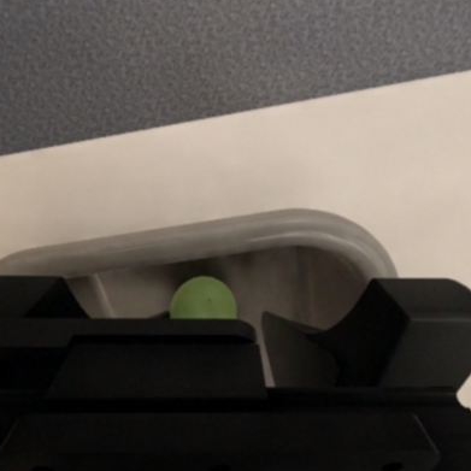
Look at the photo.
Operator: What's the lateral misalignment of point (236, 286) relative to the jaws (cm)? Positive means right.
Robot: 1.4
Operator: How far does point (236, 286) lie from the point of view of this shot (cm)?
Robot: 17.5
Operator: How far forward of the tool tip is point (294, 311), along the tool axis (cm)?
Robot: 2.1
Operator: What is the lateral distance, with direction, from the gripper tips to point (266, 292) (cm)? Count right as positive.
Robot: 3.6
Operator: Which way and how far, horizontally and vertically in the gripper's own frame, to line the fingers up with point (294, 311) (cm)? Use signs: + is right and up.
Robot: 5.8, -2.0
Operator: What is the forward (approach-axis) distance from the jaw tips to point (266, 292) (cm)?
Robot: 2.3
